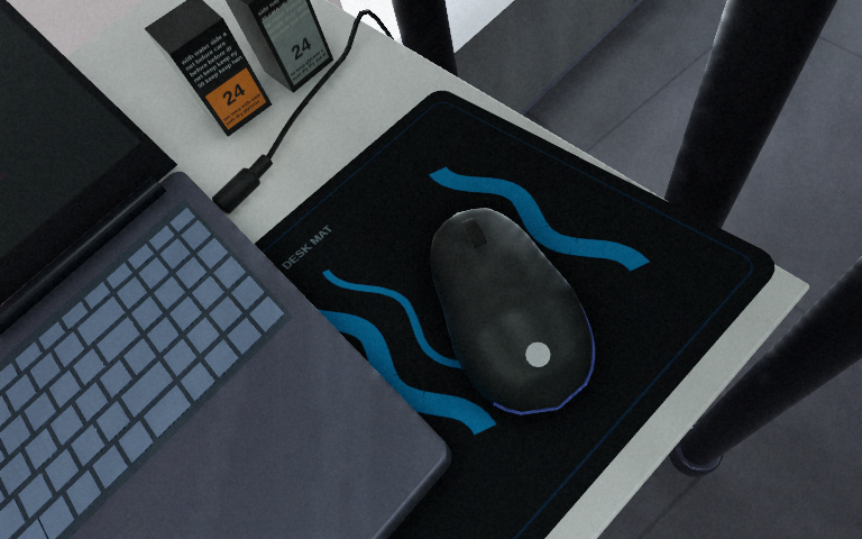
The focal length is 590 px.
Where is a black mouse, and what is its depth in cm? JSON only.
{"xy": [530, 366], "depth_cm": 23.9}
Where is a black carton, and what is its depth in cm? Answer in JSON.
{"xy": [230, 99], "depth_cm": 34.6}
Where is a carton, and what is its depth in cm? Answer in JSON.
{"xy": [306, 53], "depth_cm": 35.9}
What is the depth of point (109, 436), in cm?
26.4
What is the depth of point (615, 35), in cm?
118.2
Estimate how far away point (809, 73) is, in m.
1.062
